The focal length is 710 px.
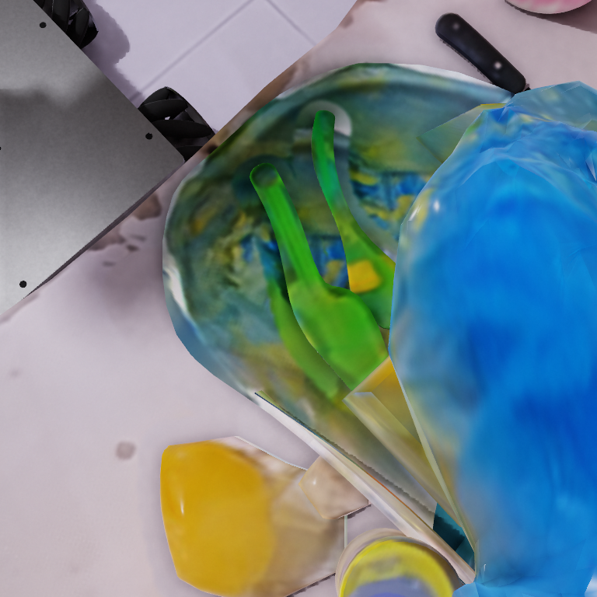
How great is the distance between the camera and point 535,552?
1.225 ft

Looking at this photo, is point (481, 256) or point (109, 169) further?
point (109, 169)

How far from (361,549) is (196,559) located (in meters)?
0.116

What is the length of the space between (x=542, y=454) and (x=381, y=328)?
0.206 metres

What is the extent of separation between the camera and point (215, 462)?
0.500 meters

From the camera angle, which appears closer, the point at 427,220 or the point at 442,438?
the point at 427,220

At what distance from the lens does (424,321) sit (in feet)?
1.069

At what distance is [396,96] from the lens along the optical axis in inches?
22.45

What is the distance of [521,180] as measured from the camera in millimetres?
275

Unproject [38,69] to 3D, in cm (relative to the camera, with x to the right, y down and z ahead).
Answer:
(-36.8, -32.4, 99.8)

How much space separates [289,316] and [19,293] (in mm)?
541

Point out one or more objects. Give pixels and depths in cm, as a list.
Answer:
- black handled knife (459, 36): 57.6 cm
- green spatula (324, 326): 50.7 cm

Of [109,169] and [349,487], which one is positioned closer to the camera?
[349,487]

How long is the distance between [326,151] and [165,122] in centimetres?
65.5

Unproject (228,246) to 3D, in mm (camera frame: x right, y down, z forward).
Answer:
(-54, -40, 545)

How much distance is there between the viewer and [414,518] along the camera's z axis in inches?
17.34

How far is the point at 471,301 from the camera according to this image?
31.4 cm

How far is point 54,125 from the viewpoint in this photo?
98.3 centimetres
